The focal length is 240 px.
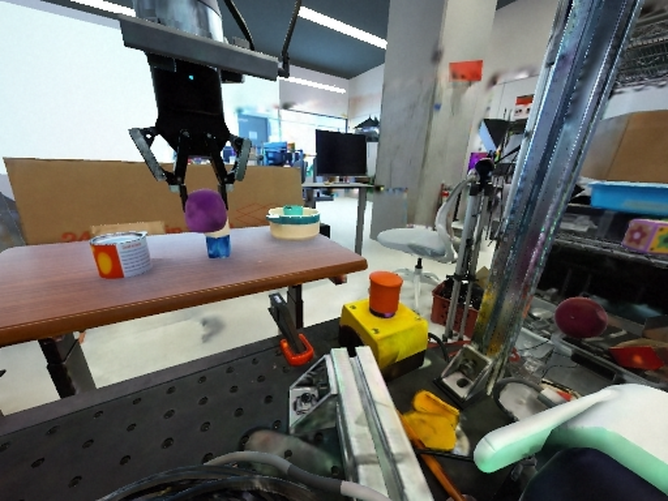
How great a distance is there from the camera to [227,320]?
1.51m

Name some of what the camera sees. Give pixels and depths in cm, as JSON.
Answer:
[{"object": "purple ball", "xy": [205, 201], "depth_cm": 32.1}, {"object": "cream pot", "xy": [282, 223], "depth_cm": 53.7}]

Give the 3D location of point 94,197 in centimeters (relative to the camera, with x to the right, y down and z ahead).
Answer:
(-51.6, -11.4, 52.2)

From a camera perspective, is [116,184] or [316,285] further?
[316,285]

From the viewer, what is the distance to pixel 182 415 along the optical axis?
0.20 meters

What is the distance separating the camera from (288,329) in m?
0.28

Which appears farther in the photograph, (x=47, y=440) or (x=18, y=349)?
(x=18, y=349)

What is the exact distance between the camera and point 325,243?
553mm

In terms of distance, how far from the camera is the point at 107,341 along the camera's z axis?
1307 mm

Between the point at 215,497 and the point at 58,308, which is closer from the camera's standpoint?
the point at 215,497

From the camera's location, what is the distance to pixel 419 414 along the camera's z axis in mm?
218

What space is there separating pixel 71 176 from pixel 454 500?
78.0cm

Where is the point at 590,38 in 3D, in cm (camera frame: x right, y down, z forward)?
(17.8, -14.7, 16.8)

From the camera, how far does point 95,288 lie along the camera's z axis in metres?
0.33

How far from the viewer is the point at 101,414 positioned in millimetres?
200

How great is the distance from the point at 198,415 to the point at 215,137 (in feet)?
1.04

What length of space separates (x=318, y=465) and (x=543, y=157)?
29.3cm

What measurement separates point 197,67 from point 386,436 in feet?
1.29
